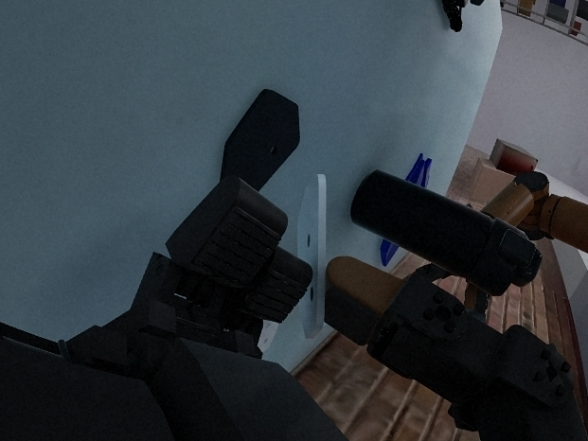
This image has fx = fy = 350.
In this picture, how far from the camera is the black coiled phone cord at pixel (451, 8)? 34.5 cm or so.
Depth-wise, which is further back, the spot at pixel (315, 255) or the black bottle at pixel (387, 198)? The more distant is the black bottle at pixel (387, 198).
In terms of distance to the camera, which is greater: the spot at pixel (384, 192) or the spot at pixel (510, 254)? The spot at pixel (384, 192) is farther.
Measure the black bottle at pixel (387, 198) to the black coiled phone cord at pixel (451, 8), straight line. They're about 25.4 cm apart.
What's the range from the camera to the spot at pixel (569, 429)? Roughly 7.5 cm from the viewpoint.
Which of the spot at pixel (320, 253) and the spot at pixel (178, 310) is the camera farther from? That would be the spot at pixel (320, 253).
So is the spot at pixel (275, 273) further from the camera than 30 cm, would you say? No.
